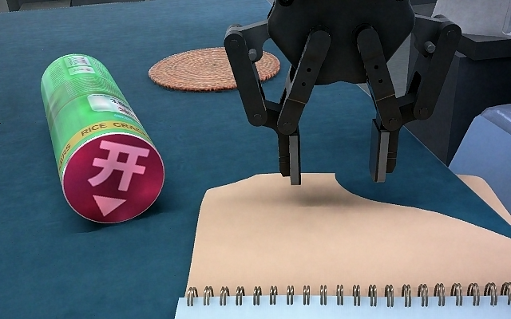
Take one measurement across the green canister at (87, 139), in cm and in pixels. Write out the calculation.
Real span ≈ 6.2 cm
Endpoints: (53, 147), (143, 127)
Span in the image = sqrt((143 - 53)^2 + (147 - 127)^2) = 92 px
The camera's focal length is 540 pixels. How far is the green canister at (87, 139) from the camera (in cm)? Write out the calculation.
Depth = focal length * real span / span in the image = 540 * 6.2 / 92 = 36.4 cm
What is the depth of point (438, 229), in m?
0.334
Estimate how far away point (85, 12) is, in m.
0.983
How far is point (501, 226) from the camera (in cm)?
33.9
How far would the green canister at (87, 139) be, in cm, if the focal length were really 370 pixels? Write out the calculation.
Depth = focal length * real span / span in the image = 370 * 6.2 / 92 = 24.9 cm
